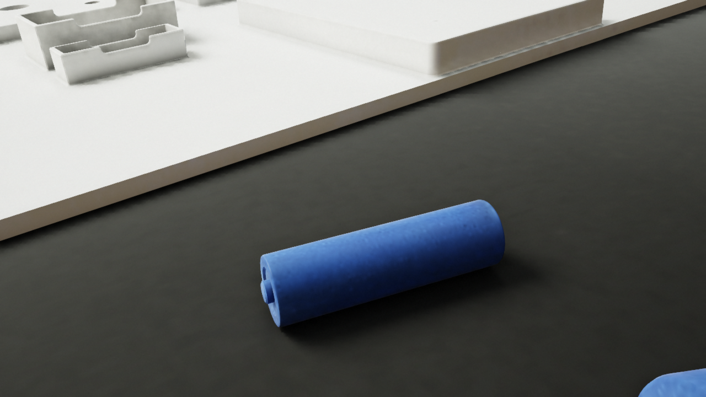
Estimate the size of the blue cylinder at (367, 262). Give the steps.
Actual size ~ 5.1 cm
Edges: (262, 293), (501, 225)
Apparent size = sqrt((501 - 262)**2 + (293 - 225)**2) = 248 px
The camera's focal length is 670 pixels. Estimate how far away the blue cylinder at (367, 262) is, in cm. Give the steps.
Distance from the camera = focal length * actual size / apparent size = 670 * 5.1 / 248 = 13.8 cm
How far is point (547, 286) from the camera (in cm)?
14.0
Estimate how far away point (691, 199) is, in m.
0.169
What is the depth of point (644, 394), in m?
0.080
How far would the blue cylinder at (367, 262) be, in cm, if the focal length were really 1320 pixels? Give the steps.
Distance from the camera = focal length * actual size / apparent size = 1320 * 5.1 / 248 = 27.1 cm
